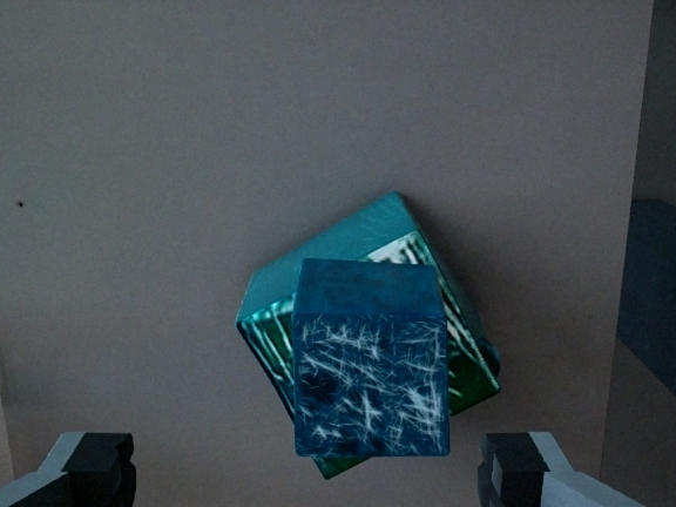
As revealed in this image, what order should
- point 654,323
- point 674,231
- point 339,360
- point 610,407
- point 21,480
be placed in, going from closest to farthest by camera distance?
point 21,480 → point 339,360 → point 654,323 → point 674,231 → point 610,407

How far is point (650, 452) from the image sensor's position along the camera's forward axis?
124.9 centimetres

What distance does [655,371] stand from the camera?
82.0 centimetres

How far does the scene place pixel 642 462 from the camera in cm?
125.5

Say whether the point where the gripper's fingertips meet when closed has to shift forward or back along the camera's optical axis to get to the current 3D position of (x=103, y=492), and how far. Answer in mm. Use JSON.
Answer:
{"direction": "back", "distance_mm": 21}

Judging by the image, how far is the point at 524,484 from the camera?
0.453 feet

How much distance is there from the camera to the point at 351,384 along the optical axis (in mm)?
234

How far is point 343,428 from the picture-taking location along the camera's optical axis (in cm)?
23.8

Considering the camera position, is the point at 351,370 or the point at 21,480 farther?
the point at 351,370

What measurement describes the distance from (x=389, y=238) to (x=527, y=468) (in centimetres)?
15.5

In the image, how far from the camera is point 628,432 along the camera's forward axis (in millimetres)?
1237

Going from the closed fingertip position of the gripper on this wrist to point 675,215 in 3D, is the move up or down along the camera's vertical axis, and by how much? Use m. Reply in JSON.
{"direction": "up", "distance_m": 0.101}

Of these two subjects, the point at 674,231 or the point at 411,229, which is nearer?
the point at 411,229

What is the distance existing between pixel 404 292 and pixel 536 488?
115 mm

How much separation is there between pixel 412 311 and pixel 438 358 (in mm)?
18

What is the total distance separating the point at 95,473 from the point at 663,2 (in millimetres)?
1125

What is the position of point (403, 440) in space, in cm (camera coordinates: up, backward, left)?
(-6.5, -23.9, -2.3)

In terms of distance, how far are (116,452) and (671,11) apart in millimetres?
1123

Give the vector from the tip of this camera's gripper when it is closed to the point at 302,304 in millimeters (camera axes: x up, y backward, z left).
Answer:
(29, -78, 5)

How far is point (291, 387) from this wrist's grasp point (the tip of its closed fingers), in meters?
0.142

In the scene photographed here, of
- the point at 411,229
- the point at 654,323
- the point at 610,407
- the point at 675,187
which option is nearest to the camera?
the point at 411,229

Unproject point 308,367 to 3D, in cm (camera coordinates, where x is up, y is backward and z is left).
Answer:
(-3.9, -23.2, 1.0)

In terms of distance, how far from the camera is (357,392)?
9.24 inches

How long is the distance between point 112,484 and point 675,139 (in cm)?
113.7

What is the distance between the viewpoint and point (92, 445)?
0.142 meters

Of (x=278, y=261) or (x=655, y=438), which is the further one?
(x=655, y=438)

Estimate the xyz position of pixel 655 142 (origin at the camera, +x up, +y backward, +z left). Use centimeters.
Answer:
(17.4, -109.2, -49.8)
